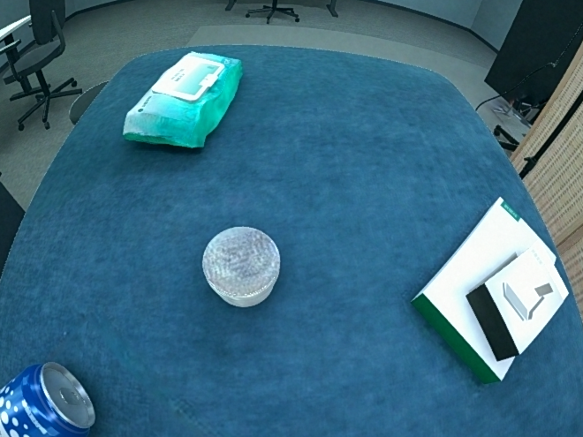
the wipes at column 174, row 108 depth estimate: 29 centimetres
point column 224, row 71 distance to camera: 35 centimetres
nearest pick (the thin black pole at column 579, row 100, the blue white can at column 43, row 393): The blue white can
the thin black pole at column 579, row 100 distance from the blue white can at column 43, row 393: 101 centimetres
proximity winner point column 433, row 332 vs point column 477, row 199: Point column 433, row 332
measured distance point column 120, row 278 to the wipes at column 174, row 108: 19 centimetres
